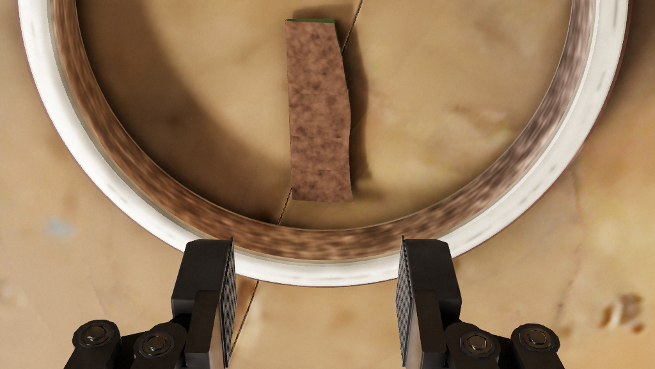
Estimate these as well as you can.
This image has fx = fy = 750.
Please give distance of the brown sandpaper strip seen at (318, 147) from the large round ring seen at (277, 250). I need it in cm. 3
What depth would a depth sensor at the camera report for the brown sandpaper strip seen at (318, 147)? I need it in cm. 23
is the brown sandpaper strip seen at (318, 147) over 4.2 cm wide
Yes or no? no
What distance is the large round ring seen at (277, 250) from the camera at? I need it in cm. 24
